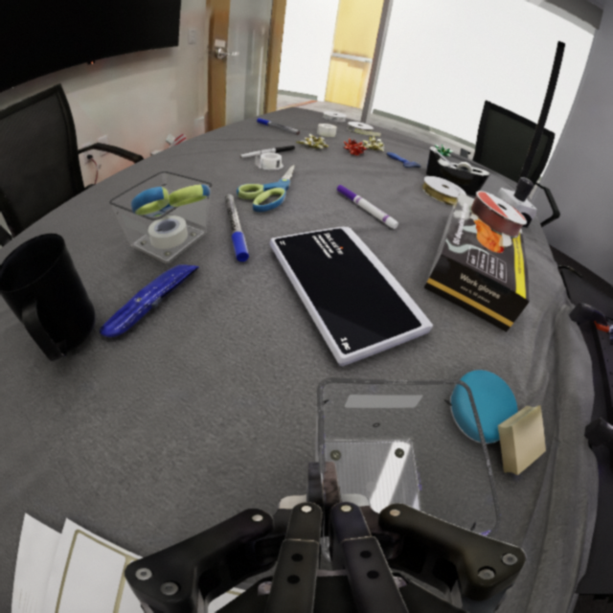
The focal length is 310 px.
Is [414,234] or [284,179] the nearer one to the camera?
[414,234]

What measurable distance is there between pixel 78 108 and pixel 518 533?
2146 mm

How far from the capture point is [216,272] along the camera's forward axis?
36.0 cm

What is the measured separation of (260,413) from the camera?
0.828 ft

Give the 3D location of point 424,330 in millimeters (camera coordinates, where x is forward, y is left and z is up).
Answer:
(321, -130, -27)

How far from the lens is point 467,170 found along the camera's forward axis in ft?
1.996

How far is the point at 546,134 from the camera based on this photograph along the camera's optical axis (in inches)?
45.03

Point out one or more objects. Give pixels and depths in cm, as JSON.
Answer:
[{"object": "black mug", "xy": [49, 274], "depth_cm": 19.5}, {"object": "red white ribbon spool", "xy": [484, 200], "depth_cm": 41.2}, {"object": "blue utility knife", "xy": [119, 318], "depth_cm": 28.0}, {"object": "black box", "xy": [497, 266], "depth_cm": 34.2}]

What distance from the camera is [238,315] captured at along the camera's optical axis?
32.1 cm

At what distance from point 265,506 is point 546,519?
0.273 meters

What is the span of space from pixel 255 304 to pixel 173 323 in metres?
0.091

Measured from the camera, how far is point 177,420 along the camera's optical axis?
23.7cm

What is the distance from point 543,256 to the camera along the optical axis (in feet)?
1.664

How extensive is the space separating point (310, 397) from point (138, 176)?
1.818 feet

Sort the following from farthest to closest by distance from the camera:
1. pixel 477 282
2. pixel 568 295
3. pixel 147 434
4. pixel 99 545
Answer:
pixel 568 295 > pixel 477 282 > pixel 147 434 > pixel 99 545

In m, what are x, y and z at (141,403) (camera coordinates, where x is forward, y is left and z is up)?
(0.240, 0.148, -0.087)

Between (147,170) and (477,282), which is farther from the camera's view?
(147,170)

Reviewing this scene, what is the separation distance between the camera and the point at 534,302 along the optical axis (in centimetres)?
40.4
